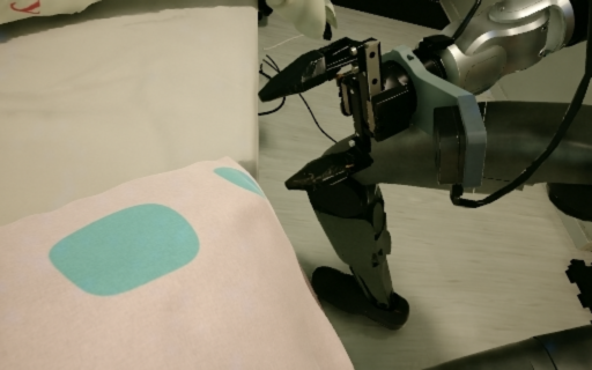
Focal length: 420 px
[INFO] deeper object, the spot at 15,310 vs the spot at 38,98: spot at 38,98
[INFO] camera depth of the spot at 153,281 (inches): 6.0
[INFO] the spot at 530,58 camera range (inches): 14.2
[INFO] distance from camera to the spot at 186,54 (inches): 18.4
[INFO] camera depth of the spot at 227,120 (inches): 16.5
